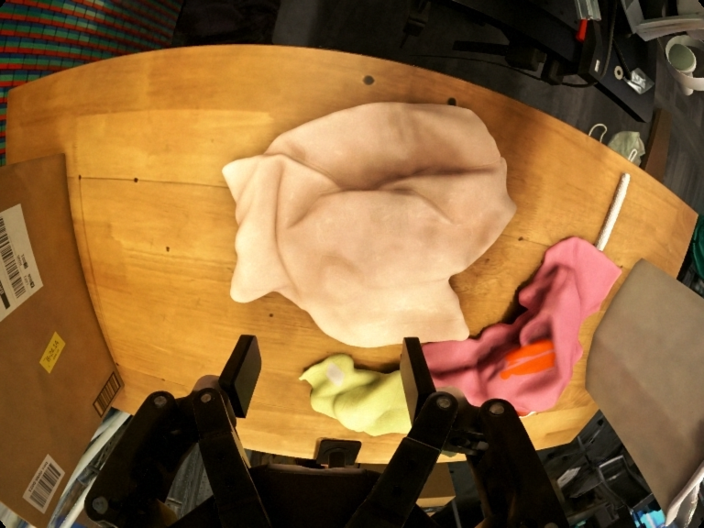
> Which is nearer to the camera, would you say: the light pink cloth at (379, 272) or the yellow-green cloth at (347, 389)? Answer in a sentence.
Of the light pink cloth at (379, 272) and the yellow-green cloth at (347, 389), nearest the camera position is the light pink cloth.
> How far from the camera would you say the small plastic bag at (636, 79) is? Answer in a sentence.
The depth of the small plastic bag at (636, 79) is 0.24 meters.
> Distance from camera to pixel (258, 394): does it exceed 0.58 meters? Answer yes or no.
no
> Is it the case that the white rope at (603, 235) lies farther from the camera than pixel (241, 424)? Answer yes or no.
no
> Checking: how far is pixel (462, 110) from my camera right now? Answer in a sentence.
The distance between the lens and pixel (462, 110) is 0.22 meters.
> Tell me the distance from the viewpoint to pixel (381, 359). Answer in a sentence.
The image puts pixel (381, 359) at a depth of 0.36 meters.
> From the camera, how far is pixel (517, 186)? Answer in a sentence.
Measured from the camera, pixel (517, 186) is 0.27 meters away.
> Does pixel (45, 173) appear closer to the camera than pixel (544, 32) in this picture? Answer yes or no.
yes
